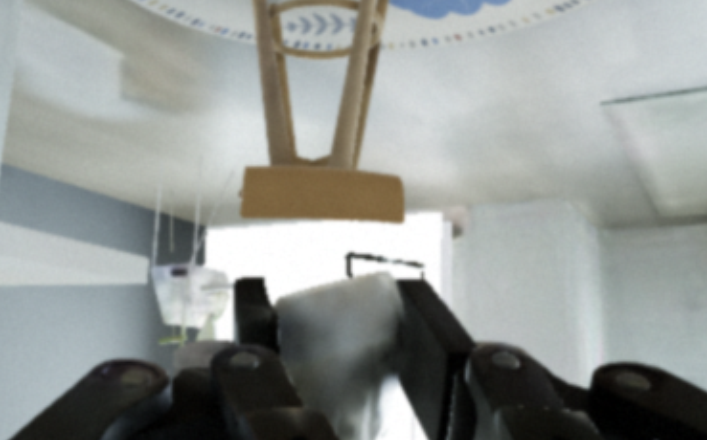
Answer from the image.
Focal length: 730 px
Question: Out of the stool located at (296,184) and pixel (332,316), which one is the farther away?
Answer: the stool located at (296,184)

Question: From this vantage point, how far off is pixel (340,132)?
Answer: 172.0 cm

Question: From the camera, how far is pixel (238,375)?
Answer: 11.7 cm

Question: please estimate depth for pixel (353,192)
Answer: 161.1 cm

